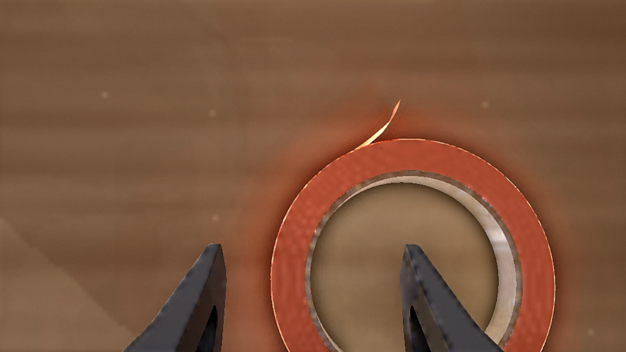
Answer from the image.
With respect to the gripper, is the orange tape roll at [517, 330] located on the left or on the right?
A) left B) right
B)

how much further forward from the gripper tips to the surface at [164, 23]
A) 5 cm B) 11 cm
B)

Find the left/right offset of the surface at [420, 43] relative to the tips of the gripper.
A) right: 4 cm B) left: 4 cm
A)

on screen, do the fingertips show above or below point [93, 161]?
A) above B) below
B)

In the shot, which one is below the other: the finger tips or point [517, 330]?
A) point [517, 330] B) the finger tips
A)

